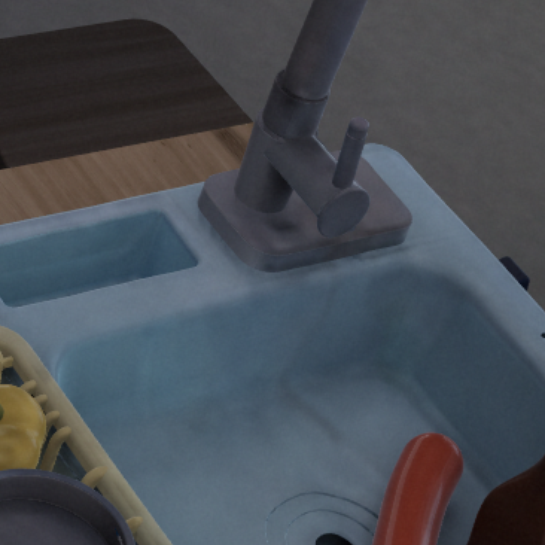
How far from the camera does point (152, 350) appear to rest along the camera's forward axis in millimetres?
1083

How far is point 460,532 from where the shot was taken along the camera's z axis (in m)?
1.11

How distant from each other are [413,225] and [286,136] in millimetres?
94

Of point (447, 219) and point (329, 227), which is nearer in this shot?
point (329, 227)

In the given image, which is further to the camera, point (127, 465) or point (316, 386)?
point (316, 386)

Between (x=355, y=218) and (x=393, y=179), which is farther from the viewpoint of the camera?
(x=393, y=179)

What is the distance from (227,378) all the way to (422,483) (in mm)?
95

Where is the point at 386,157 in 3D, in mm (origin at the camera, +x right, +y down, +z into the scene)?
(51, -51, 1199)

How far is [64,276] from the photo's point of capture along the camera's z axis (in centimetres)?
111.8

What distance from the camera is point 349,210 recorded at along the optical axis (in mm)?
1090

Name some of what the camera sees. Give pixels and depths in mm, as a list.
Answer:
- grey faucet handle [353, 143]: 1066 mm
- grey faucet spout [307, 93]: 1089 mm

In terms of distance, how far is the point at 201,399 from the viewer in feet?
3.65

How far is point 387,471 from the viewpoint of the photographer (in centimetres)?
113.2

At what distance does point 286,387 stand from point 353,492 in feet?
0.20

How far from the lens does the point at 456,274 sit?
115.1 centimetres

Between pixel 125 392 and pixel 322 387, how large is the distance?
0.357 ft

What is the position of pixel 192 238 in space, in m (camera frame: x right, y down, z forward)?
(-0.033, -0.014, 1.117)

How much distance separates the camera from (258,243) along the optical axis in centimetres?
110.9
